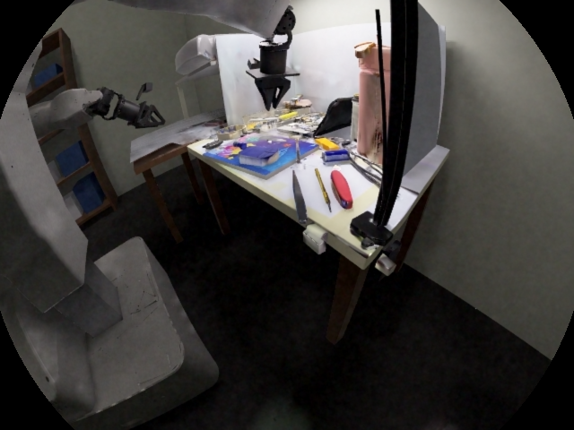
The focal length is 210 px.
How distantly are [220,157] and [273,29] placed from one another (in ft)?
0.874

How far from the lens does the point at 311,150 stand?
1.228ft

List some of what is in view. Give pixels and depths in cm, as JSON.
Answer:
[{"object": "clear parts tray", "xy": [283, 125], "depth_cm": 47.0}, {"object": "blue battery", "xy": [340, 157], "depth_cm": 32.9}, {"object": "blue container", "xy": [249, 158], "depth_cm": 32.9}, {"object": "black table clamp", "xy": [371, 230], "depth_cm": 19.7}]

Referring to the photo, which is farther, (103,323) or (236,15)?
(103,323)

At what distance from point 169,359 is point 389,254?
412mm

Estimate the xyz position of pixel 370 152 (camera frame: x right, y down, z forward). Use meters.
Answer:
(0.141, -0.105, 0.322)

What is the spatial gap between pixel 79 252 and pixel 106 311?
0.475 feet

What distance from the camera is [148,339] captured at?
31.2 centimetres

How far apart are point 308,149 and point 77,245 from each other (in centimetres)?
52.4

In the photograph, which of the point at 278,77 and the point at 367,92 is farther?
the point at 278,77

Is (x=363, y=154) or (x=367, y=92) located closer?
(x=367, y=92)

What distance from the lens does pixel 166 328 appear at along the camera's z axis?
337mm

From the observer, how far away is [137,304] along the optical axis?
37.8cm

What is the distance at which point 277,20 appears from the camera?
0.794 feet

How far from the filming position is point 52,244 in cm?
18.4

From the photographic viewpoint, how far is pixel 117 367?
0.245m

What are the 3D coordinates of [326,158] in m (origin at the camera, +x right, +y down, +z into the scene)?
(0.064, -0.093, 0.328)

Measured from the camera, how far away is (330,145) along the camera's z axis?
0.374m
